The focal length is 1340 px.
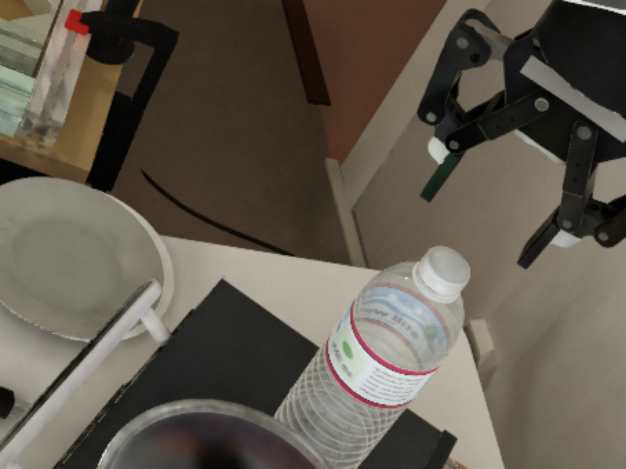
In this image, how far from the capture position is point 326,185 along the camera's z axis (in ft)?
8.346

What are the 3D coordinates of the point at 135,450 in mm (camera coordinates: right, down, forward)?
(-99, 120, 755)

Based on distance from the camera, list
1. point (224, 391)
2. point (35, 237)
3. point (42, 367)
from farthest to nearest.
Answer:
point (35, 237)
point (42, 367)
point (224, 391)

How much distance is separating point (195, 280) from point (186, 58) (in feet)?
4.782

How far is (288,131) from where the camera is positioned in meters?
2.600

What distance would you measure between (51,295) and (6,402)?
0.127m

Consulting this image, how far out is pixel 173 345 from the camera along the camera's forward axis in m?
0.886

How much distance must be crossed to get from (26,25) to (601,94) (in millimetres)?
859

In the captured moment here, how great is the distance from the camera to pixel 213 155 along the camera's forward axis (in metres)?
2.465

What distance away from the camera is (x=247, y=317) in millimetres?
929

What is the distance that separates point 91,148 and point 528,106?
74.9cm

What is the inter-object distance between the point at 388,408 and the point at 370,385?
0.025 metres

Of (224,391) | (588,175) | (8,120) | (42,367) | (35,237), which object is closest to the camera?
(588,175)

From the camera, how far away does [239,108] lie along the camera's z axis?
2.583 m

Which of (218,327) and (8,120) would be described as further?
(8,120)

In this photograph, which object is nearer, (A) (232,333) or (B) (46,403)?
(B) (46,403)

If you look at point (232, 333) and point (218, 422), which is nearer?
point (218, 422)

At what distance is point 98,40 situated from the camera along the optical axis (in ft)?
4.643

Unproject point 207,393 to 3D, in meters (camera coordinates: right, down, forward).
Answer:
(-0.068, 0.103, 0.872)

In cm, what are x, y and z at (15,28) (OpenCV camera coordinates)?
(-29.3, -20.4, 133.7)

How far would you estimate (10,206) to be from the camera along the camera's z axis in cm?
115.5

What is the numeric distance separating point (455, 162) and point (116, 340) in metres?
0.281

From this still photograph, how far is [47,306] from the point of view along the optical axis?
111.2 cm
